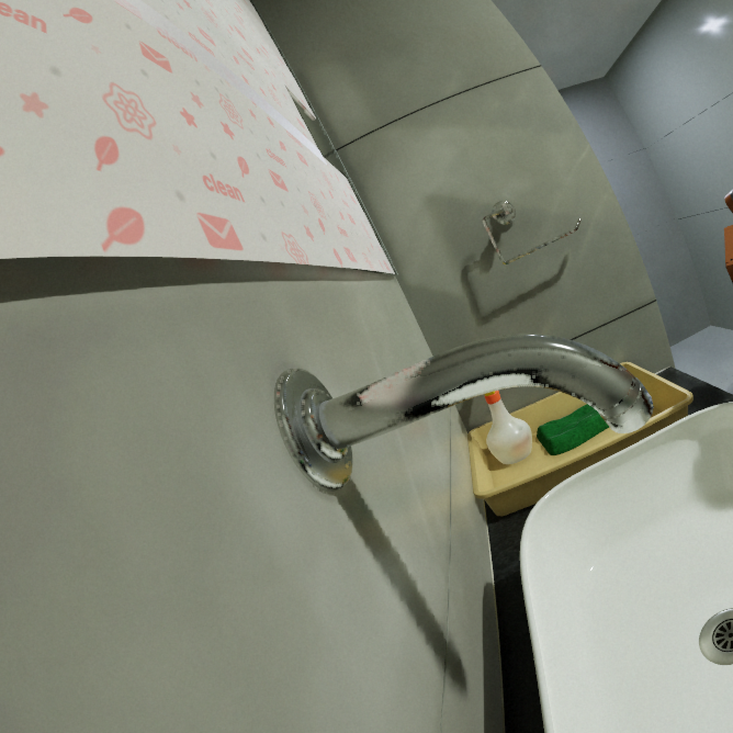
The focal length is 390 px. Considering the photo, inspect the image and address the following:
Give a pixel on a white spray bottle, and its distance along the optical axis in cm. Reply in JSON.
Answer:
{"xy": [515, 433], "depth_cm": 71.7}

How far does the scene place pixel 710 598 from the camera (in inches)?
8.73

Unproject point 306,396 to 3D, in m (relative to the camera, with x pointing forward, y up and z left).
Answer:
(0.191, -0.015, 0.030)

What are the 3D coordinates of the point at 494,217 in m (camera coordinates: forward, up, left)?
(0.747, 0.311, -0.264)

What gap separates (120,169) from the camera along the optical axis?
0.114m

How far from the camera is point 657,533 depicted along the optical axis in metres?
0.334

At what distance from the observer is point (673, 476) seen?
0.351m

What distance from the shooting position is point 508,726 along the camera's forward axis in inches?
9.34

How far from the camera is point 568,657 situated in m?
0.238

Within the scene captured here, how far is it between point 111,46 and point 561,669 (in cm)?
50.3

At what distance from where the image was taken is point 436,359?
178 mm

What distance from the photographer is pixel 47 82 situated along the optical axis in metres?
0.080

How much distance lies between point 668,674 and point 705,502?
0.221 metres

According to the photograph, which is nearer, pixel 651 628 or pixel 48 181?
pixel 48 181

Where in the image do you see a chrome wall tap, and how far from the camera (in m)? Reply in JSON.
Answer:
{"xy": [620, 403], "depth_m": 0.153}

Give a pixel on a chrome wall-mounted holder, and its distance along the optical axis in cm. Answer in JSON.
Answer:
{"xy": [504, 207], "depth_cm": 69.5}

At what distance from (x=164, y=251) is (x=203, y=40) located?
28.9cm

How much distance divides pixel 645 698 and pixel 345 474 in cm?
32.2

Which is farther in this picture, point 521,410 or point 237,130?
point 521,410

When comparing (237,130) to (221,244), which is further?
(237,130)
